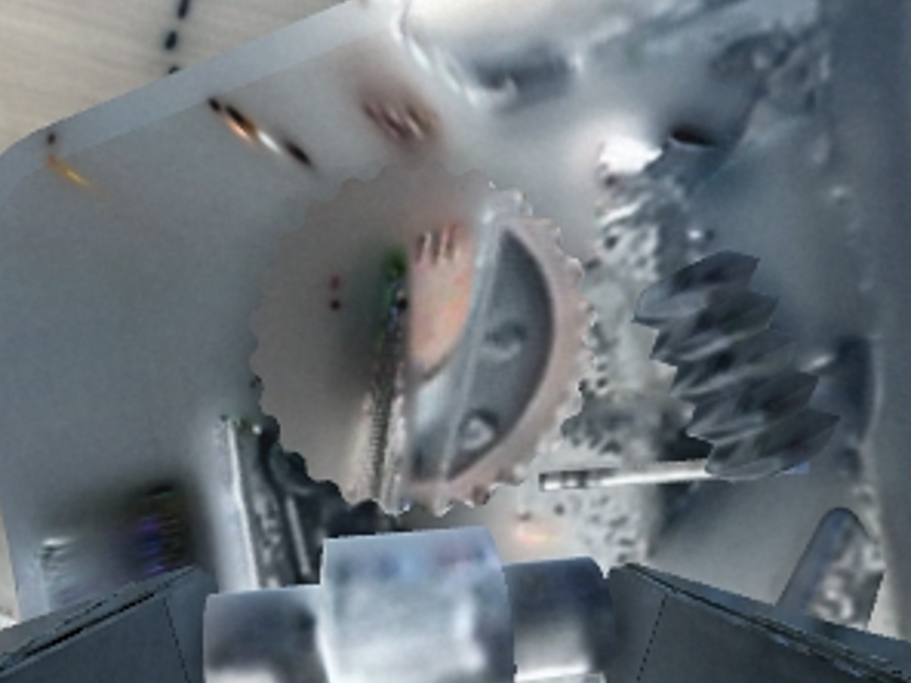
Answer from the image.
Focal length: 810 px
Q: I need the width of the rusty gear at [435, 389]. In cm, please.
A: Edge to edge, the rusty gear at [435, 389] spans 7.9 cm.
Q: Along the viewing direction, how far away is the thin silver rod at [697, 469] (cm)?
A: The estimated depth of the thin silver rod at [697, 469] from the camera is 18.5 cm.
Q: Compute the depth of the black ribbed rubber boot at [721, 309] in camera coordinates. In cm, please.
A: The black ribbed rubber boot at [721, 309] is at a depth of 16.3 cm.
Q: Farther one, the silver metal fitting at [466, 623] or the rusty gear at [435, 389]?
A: Between the silver metal fitting at [466, 623] and the rusty gear at [435, 389], the object deeper in the scene is the rusty gear.
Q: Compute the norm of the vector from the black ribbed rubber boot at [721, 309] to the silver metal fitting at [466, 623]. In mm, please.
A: A straight line from the black ribbed rubber boot at [721, 309] to the silver metal fitting at [466, 623] would be 108 mm long.
